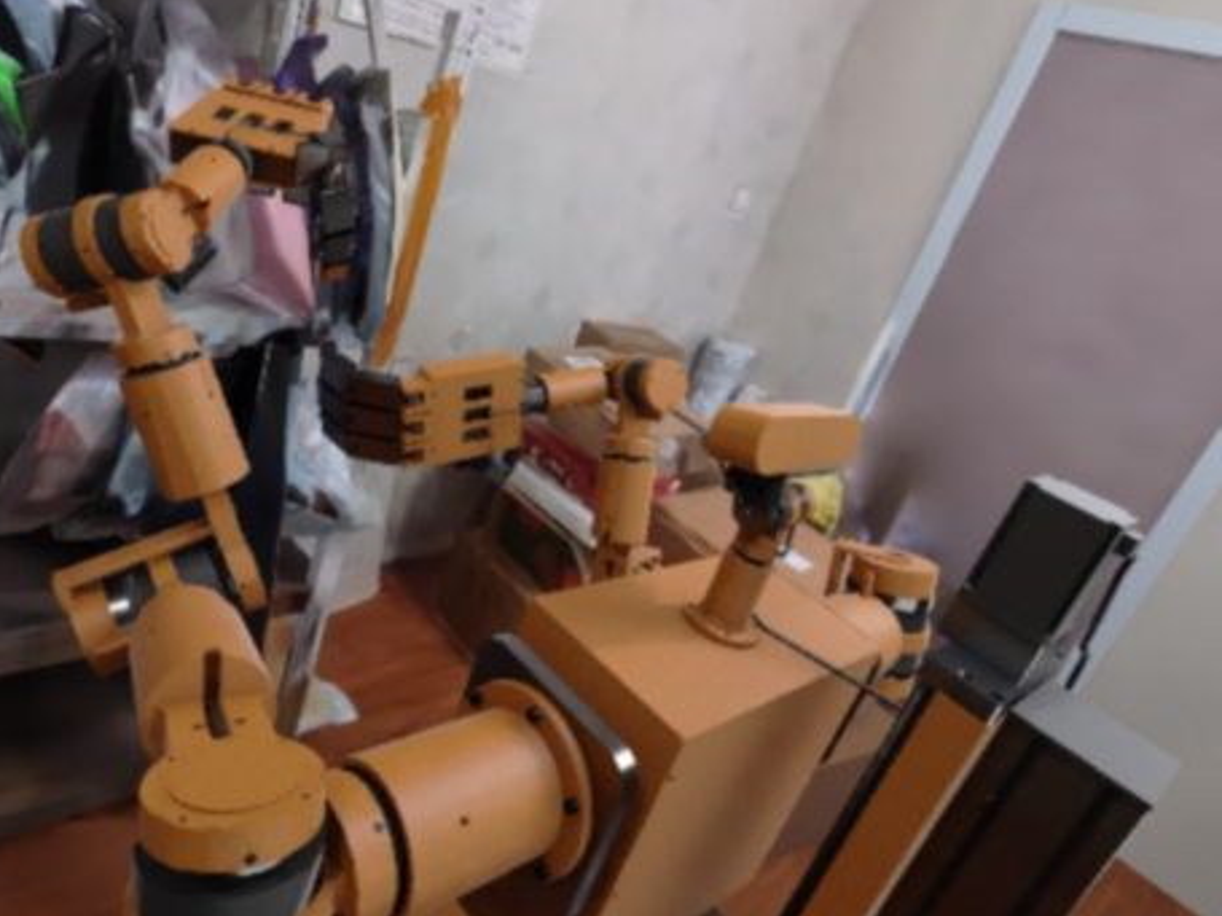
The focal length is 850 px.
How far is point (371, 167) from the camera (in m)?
1.26
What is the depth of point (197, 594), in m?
0.63
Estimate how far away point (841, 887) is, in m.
0.56
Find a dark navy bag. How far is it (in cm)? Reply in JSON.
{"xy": [361, 318], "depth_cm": 134.4}
